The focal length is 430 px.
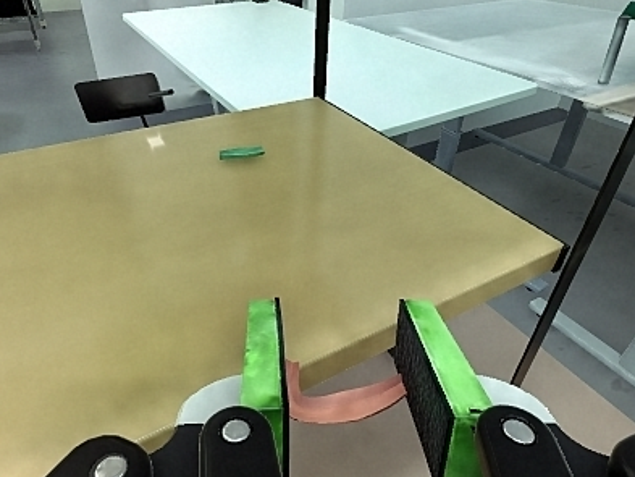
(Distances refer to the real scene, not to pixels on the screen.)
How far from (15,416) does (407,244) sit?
0.474 feet

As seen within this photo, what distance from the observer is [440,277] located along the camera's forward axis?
0.171 metres

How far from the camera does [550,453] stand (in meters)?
0.072

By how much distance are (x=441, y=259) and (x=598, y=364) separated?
60.20 inches

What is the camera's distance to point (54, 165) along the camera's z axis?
22.1cm

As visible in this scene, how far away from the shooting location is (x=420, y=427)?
102mm

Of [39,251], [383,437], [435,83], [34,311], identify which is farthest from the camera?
[435,83]

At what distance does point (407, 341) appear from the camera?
0.109 metres

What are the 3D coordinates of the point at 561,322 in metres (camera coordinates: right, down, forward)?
(0.767, 0.256, 1.480)

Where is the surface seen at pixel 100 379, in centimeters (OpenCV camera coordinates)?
(-6.4, 4.1, 12.7)

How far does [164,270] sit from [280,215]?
0.057 meters

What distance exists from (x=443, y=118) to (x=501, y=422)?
2.546ft

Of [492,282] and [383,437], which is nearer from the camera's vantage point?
[492,282]

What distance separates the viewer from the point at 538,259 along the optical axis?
0.185 metres

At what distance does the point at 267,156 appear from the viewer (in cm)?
24.1

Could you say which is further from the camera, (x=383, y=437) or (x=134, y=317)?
(x=383, y=437)

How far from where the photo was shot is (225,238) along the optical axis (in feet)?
0.594

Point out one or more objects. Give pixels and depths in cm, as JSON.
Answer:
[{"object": "pinkish-red scrap", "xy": [388, 390], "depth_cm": 11.5}]
